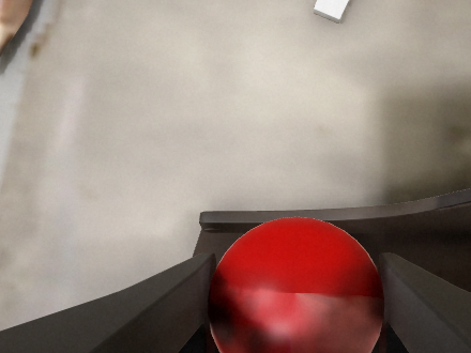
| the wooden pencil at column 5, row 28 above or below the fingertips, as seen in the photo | above |
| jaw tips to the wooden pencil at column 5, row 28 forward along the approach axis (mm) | 50 |
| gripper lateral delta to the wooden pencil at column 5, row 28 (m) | 0.071 left |
